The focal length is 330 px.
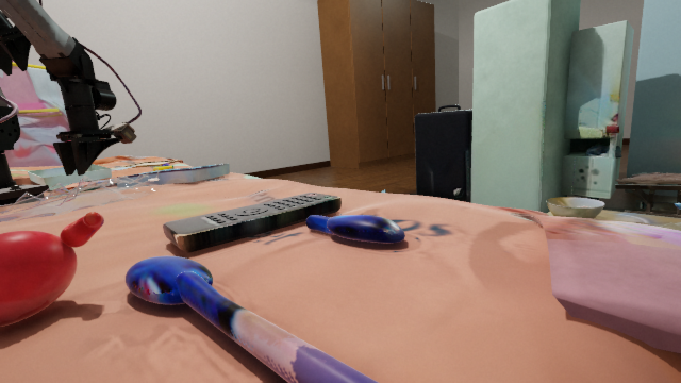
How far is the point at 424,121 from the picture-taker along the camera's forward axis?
6.764 ft

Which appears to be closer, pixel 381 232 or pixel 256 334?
pixel 256 334

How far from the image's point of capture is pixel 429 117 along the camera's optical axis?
6.652ft

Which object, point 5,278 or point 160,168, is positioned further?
point 160,168

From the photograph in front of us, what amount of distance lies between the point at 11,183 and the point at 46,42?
325mm

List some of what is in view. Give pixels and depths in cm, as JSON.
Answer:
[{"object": "red toy", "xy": [33, 281], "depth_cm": 16.3}, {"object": "black remote control", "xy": [268, 214], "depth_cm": 30.6}, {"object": "clear plastic packaging", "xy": [150, 181], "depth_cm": 54.0}, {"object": "shallow square box", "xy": [218, 168], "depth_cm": 73.7}]

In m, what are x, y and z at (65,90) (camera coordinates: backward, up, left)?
(-0.745, 0.227, 0.621)

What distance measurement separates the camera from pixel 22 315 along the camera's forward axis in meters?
0.165

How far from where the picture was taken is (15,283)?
0.157 metres

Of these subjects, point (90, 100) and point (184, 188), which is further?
point (90, 100)

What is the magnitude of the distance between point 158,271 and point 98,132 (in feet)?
2.650

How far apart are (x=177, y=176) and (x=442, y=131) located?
1662 mm

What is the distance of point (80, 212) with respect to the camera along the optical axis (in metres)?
0.420

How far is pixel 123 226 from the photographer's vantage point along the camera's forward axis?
35.3cm

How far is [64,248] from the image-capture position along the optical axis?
18.2 cm

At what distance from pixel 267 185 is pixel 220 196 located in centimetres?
8.3

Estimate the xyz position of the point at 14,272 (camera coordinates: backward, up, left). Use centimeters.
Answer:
(-15.8, -3.9, 15.6)

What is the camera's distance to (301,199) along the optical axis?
361 mm
